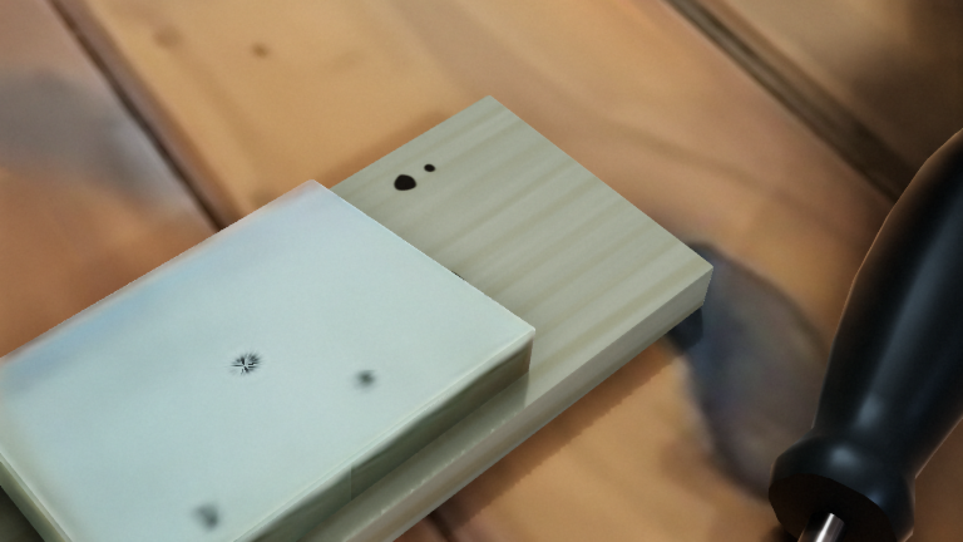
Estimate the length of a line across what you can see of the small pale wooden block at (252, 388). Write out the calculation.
Real span ≈ 7.6 cm
Edges: (27, 519), (452, 273)
Span in pixels = √((452 − 27)² + (519 − 273)²) = 491 px
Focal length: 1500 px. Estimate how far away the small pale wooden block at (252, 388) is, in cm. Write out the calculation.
Distance from the camera = focal length × real span ÷ span in pixels = 1500 × 7.6 ÷ 491 = 23.2 cm
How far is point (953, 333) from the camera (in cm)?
24.0
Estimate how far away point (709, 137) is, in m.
0.303
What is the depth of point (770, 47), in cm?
32.3
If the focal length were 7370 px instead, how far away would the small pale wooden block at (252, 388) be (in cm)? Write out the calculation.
Distance from the camera = focal length × real span ÷ span in pixels = 7370 × 7.6 ÷ 491 = 114.1 cm
